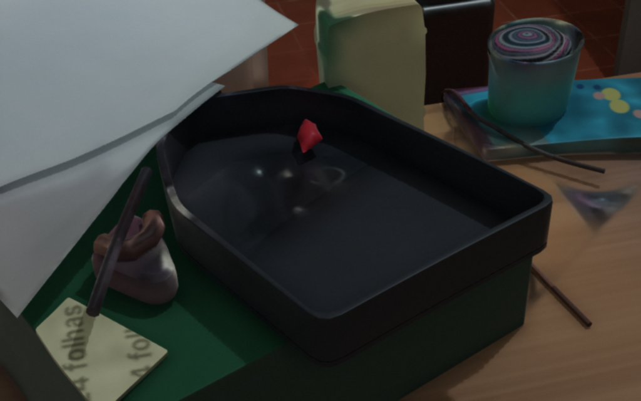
Query: Which is at a greater distance from the camera, the small red block at (313, 135) or the cream paper note at (86, 354)?
Result: small red block
Query: Distance of the black tray at (395, 192) from the lens in millimeters?
Result: 633
Query: What depth does the camera see the thin dark rod at (108, 250) at in millimeters?
Result: 553
Query: how far away is pixel (330, 170) from the camera in this shot
Use millimeters.
Result: 657
Query: How far away does pixel (66, 316) sit from the point where this was shot in millimeters?
Result: 551
Query: Is pixel (99, 12) more in the foreground than pixel (431, 291)?
Result: No
